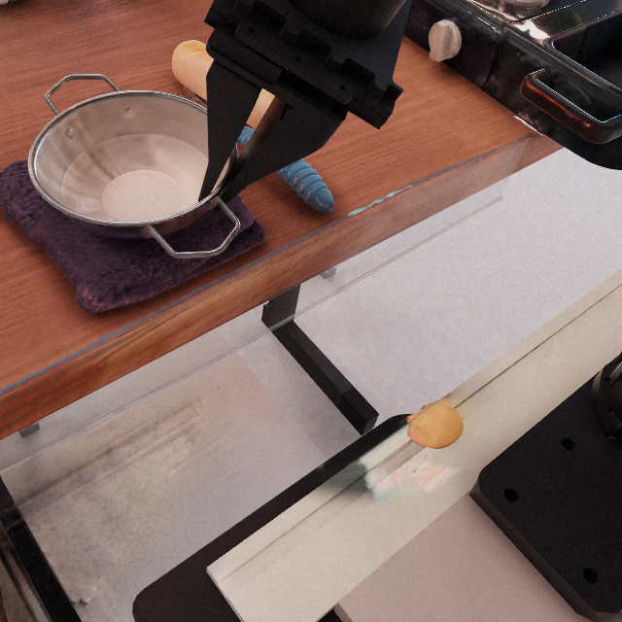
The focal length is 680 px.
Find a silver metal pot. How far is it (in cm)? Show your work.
Position in the image: (129, 173)
Edges: (35, 137), (223, 188)
Size in the image = √((223 − 35)² + (188 − 137)²) = 195 px
Actual size ≈ 9.7 cm
Depth = focal length × actual size ÷ size in the image = 680 × 9.7 ÷ 195 = 33.8 cm
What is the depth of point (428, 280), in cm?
137.8
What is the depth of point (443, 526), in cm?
27.5
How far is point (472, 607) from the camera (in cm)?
25.6
